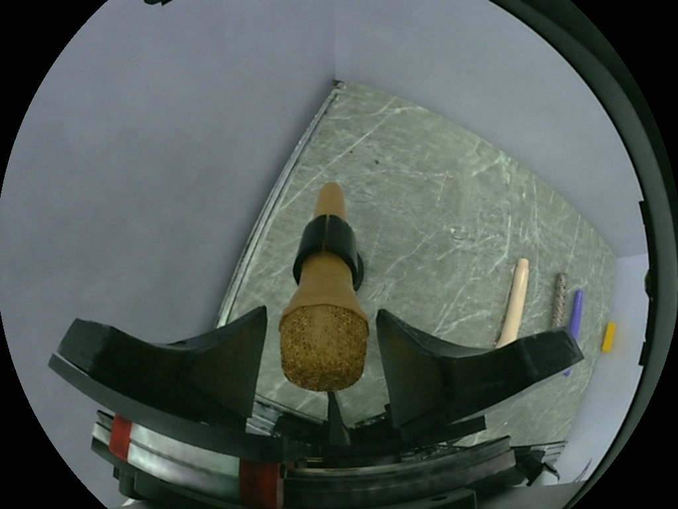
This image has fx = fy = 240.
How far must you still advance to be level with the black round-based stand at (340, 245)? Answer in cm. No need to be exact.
3 centimetres ahead.
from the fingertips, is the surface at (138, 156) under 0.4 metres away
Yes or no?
yes
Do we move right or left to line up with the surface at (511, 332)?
It's right for the surface at (511, 332).
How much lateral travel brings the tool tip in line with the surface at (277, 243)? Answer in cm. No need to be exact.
Looks like 9 centimetres left.
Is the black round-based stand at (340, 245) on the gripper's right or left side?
I'd say right.
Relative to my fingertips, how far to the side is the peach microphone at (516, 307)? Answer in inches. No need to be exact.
About 15 inches right, I think.
